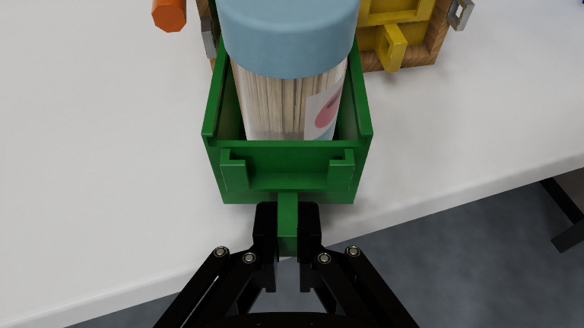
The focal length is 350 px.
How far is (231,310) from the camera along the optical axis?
4.28 inches

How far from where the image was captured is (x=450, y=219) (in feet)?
2.763

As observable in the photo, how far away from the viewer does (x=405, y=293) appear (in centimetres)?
74.3

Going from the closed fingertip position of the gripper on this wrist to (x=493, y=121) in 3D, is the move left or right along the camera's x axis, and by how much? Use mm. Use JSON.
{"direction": "right", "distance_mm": 121}

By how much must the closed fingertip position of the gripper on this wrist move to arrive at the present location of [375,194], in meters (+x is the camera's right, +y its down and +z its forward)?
(0.044, -0.002, 0.029)

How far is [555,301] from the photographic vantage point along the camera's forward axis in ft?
2.408

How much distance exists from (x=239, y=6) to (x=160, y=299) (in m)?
0.756

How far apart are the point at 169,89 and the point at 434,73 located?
173mm

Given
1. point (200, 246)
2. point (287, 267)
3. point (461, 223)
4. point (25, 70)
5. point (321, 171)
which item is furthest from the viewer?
point (461, 223)

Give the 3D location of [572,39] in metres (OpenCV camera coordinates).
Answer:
(0.203, -0.090, 0.254)

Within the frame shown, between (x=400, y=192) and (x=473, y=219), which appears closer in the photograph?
(x=400, y=192)

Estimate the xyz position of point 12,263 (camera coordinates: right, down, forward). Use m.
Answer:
(-0.126, 0.045, 0.158)

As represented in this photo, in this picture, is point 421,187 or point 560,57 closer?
point 421,187

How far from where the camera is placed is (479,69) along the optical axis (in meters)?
0.235

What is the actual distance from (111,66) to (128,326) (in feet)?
2.119

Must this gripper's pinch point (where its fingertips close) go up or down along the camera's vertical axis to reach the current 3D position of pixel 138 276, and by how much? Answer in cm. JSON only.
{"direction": "down", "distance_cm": 3.2}

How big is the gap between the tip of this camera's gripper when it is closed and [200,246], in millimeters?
48

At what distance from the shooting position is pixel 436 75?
9.10 inches

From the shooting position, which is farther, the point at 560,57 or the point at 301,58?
the point at 560,57

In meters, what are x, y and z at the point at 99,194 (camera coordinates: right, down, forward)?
(-0.098, 0.016, 0.179)

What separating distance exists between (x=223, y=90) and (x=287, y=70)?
39mm

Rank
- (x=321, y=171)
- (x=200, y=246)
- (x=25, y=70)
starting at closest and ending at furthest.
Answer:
(x=321, y=171)
(x=200, y=246)
(x=25, y=70)

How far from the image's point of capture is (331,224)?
169 mm

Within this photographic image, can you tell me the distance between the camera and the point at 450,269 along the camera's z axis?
77.2cm

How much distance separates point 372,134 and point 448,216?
0.818 meters

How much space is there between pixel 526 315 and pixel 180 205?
81.6cm

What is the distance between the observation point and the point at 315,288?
0.127 meters
